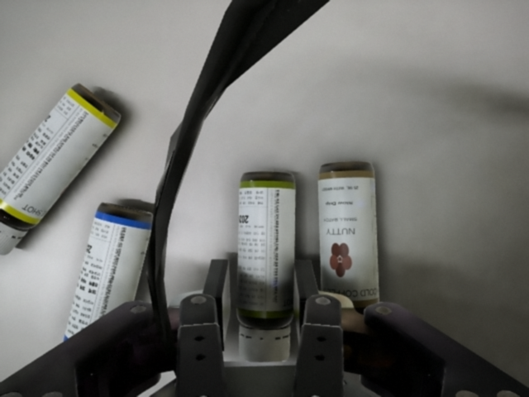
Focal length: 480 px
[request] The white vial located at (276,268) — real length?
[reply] About 6.4 centimetres
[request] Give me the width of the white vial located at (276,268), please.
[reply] About 2.3 centimetres
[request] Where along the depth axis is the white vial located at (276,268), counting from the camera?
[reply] About 19.5 centimetres
